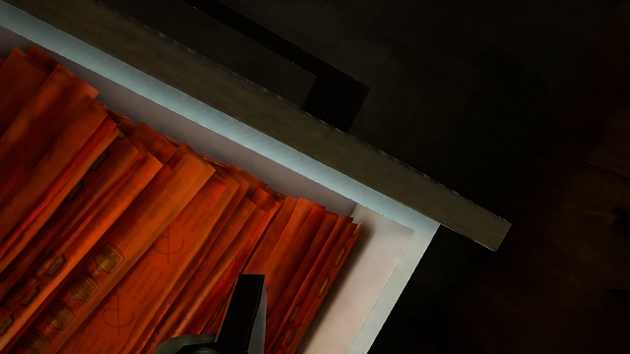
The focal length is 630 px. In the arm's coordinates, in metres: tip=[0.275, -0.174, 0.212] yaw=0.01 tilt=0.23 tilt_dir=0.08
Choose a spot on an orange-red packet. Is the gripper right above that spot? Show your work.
Orange-red packet: pixel (236, 221)
Going straight down, the gripper lands at: (288, 151)
Offset right in the image ≈ -0.023 m
Offset up in the image ≈ -0.059 m
Image right, in the arm's axes = (cos(yaw), sin(yaw)) = (cos(0.01), sin(0.01)) = (1.000, 0.010)
Image up, in the arm's axes = (-sin(yaw), cos(yaw)) = (-0.010, 1.000)
Move = offset right × image right + offset up × image up = -0.023 × (1.000, 0.010) + (-0.059) × (-0.010, 1.000) = (-0.022, -0.059) m
Goal = tip + move = (0.275, -0.174) + (-0.022, -0.059) = (0.253, -0.233) m
Distance to move = √((-0.022)² + (-0.059)²) = 0.063 m
Lined up (within 0.02 m)? 0.063 ≥ 0.02, so no
